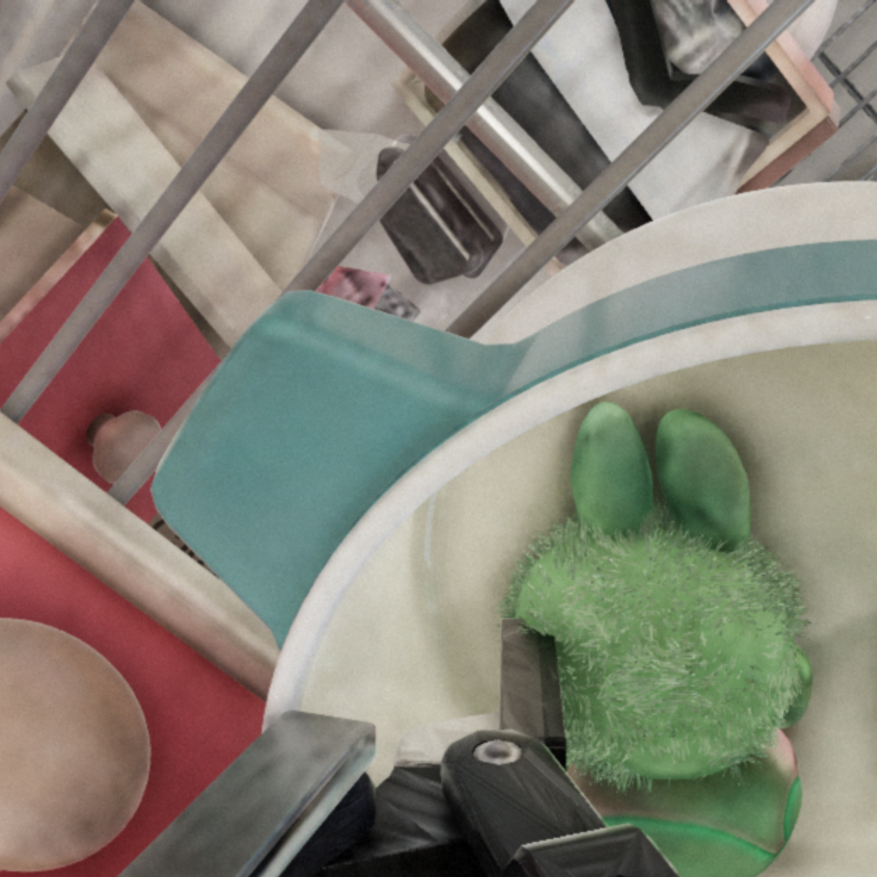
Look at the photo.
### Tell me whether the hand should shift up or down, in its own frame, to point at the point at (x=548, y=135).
Up

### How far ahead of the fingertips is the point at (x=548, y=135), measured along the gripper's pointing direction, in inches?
14 in

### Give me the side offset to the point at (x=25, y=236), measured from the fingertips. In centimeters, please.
Left: 19 cm

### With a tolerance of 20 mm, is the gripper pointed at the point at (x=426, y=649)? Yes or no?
No

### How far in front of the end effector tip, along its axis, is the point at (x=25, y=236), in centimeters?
22 cm

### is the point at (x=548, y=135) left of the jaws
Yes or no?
Yes

